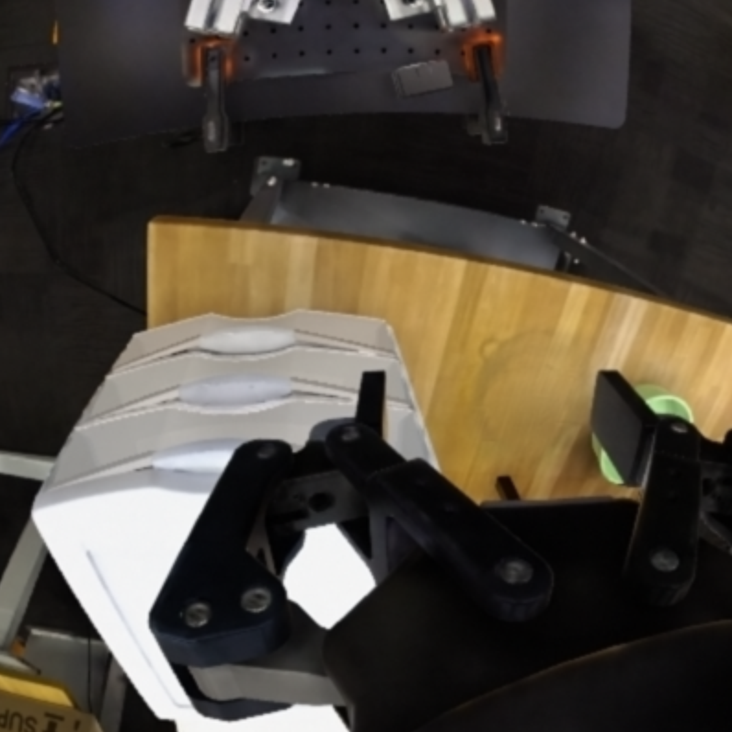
Tell me the sideways distance I'd have to cover to line up with the point at x=208, y=409. Measure in centimetres. No need to be exact.
=> 16 cm left
how far do the fingers have to go forward to get to the point at x=78, y=552
Measure in centimetres. No need to be exact.
=> 6 cm
L/R offset to the point at x=78, y=552 from the tips (centimetres)? No need to be exact.
=> 24 cm left
Distance from the jaw tips to the point at x=354, y=0 along the approach axis (centimetres)? No need to be exact.
=> 36 cm
How much do the fingers need to go left or right to get in line with the point at x=354, y=0 (centimetres)? No need to be exact.
=> 7 cm left
Distance from the jaw tips to the point at x=208, y=409 along the approach axis (centimetres)? No need to be exact.
=> 15 cm
